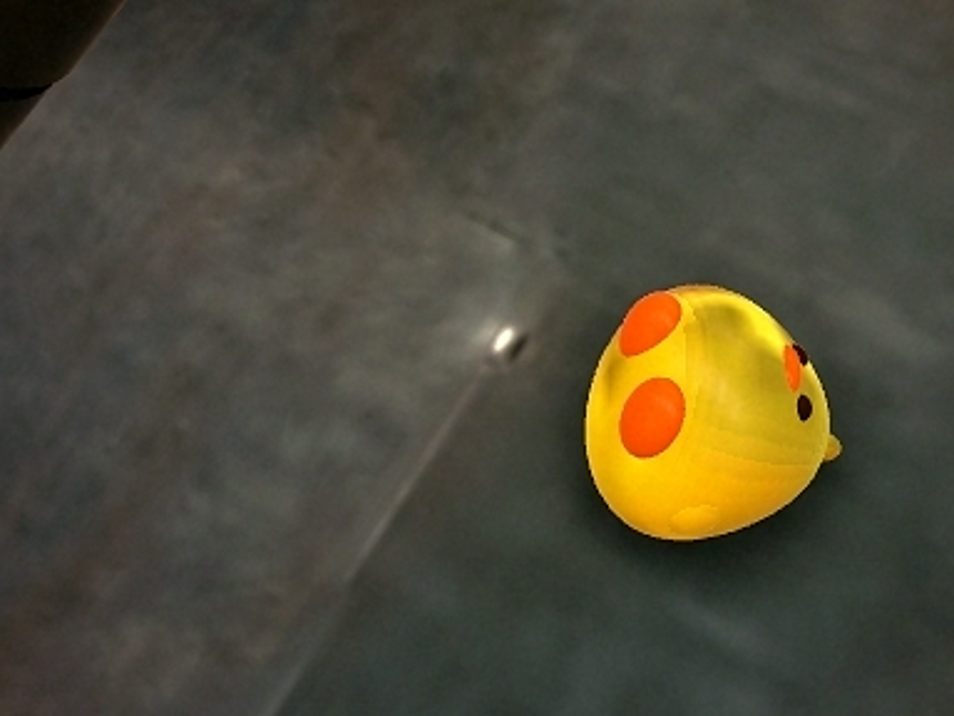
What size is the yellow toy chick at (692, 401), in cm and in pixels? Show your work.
Physical size ≈ 3.4 cm
Endpoints: (643, 295), (750, 524)
Apparent size = √((750 − 643)² + (524 − 295)²) = 253 px
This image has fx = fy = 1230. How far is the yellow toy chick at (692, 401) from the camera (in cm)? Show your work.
Depth = focal length × physical size / apparent size = 1230 × 3.4 / 253 = 16.5 cm
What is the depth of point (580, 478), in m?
0.190
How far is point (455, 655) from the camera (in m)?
0.183
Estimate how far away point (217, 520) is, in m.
0.196
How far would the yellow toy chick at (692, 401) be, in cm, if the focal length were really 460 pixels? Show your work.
Depth = focal length × physical size / apparent size = 460 × 3.4 / 253 = 6.2 cm
